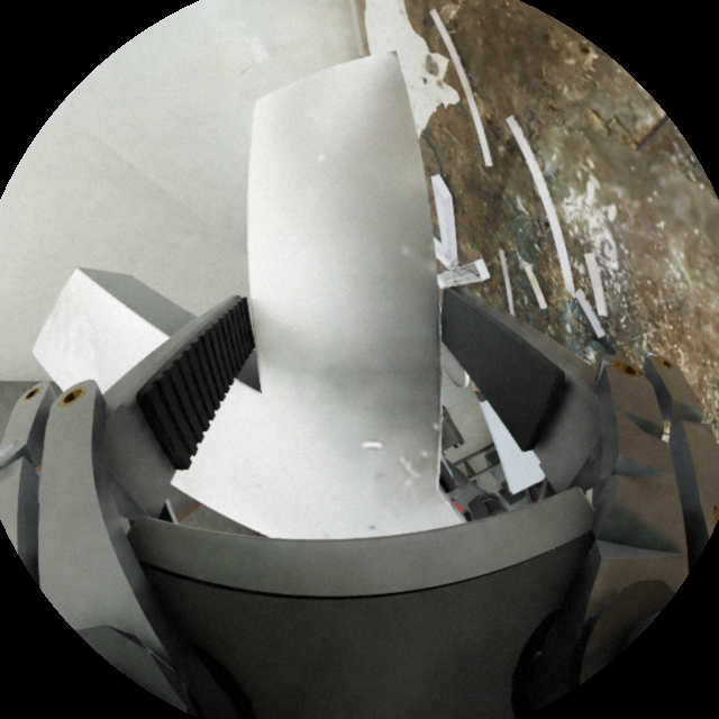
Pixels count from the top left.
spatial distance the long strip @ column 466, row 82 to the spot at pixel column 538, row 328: 41.6 centimetres
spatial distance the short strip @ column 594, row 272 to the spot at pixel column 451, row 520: 31.3 centimetres
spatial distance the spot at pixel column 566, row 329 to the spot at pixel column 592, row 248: 15.1 centimetres
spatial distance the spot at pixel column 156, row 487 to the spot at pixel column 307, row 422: 6.6 centimetres
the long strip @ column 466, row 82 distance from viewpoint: 20.8 centimetres
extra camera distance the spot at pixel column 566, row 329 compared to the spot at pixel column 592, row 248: 11.7 centimetres
